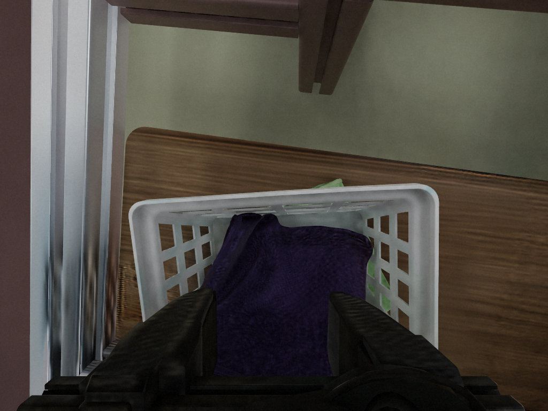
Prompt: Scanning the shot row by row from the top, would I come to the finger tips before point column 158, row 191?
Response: No.

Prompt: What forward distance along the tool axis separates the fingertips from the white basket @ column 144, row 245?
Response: I'd say 0.046m.

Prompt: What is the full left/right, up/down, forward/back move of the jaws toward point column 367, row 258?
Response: It needs 0.057m to the right, 0.008m up and 0.068m forward.

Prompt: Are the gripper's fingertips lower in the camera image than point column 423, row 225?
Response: Yes.

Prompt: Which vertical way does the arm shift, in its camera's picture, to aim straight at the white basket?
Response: The gripper should go up.

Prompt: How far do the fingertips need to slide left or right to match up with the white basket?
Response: From here, 0.070m to the left.

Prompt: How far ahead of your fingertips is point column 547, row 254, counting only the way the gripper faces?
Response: Approx. 0.092m.

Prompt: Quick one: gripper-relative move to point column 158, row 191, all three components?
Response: Estimate: 0.089m to the left, 0.050m up and 0.112m forward.

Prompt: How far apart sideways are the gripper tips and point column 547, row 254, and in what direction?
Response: Best guess: 0.191m to the right.

